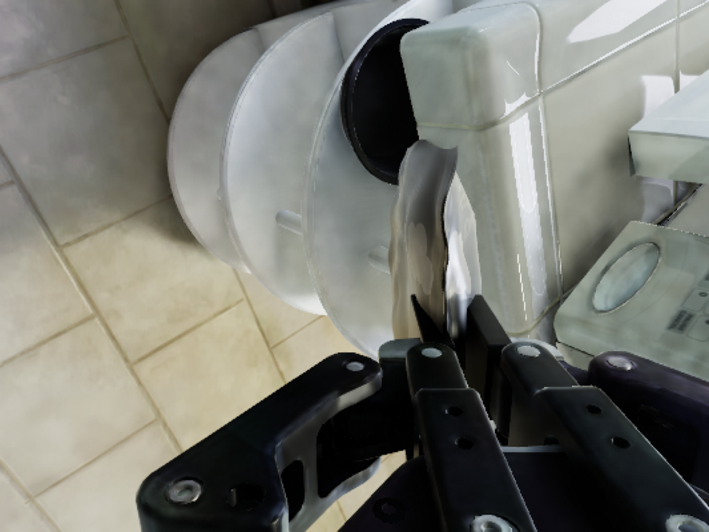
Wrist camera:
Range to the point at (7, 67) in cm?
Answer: 92.1
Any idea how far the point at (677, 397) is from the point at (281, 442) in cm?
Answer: 7.8
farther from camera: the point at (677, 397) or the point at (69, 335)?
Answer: point at (69, 335)
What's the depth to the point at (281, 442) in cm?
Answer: 9.6
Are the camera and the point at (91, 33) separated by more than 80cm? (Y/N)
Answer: Y
